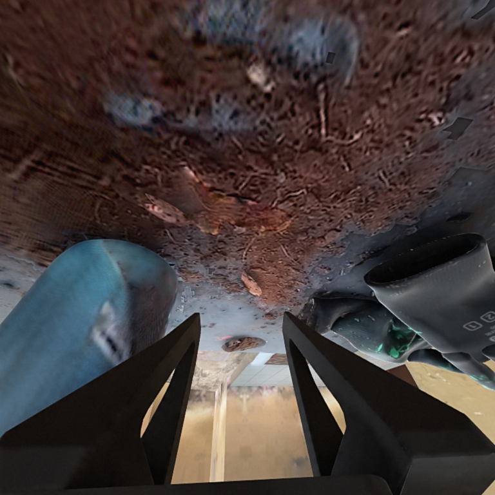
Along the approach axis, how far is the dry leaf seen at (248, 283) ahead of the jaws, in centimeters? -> The dry leaf seen at (248, 283): 6.2 cm.
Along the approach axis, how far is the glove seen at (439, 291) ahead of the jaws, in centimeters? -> The glove seen at (439, 291): 2.9 cm.
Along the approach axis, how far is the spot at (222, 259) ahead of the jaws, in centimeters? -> The spot at (222, 259): 5.1 cm.
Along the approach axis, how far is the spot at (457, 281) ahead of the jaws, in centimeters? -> The spot at (457, 281): 2.3 cm.
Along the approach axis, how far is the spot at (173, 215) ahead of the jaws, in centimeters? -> The spot at (173, 215): 3.1 cm.
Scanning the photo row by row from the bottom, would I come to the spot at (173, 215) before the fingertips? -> No.
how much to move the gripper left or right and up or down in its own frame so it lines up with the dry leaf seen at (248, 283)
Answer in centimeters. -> Go 0.7 cm to the right and 1.1 cm down.
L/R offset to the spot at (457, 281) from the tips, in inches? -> 6.2 in to the right or so.
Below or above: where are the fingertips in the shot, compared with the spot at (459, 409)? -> The fingertips appear above the spot at (459, 409) in the shot.
